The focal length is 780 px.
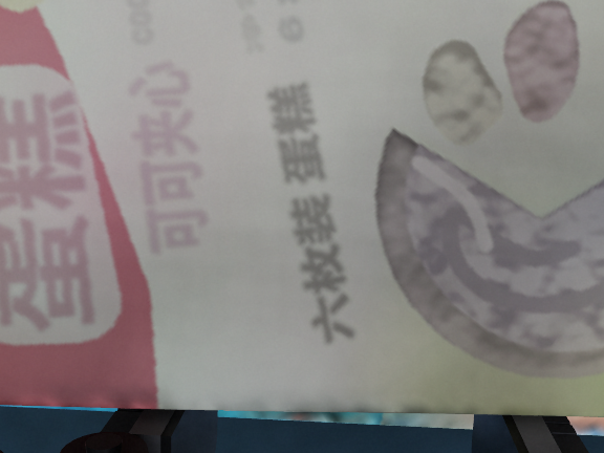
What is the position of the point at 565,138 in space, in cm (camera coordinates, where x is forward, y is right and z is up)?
(12.6, 4.3, 1.4)

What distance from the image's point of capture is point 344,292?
12.5 centimetres

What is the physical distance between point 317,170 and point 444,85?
24 millimetres

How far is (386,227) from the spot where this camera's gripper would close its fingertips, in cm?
4.6

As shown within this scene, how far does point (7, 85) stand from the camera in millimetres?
120

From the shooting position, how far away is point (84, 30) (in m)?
0.12

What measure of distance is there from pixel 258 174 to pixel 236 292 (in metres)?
0.02

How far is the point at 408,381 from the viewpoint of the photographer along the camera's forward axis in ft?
0.41

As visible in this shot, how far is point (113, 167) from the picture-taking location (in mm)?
122

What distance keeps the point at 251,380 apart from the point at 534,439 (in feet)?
0.15

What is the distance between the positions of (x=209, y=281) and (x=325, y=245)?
0.75 inches

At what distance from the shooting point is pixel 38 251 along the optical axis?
12.2 centimetres

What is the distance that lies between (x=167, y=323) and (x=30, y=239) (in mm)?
24

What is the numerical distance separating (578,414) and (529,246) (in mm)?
29

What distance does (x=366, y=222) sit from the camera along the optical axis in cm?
12.5

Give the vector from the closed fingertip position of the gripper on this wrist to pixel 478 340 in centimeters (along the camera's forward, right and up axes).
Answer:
(-2.5, 2.0, 1.8)

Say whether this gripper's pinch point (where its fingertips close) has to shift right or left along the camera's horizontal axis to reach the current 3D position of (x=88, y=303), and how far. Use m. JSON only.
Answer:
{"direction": "left", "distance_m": 0.041}

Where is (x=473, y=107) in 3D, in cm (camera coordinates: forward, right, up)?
(12.4, 2.7, 1.9)

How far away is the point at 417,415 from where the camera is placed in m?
0.19

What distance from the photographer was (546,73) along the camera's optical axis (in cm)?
12.5

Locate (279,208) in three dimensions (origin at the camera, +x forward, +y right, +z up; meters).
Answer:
(0.124, -0.004, 0.003)
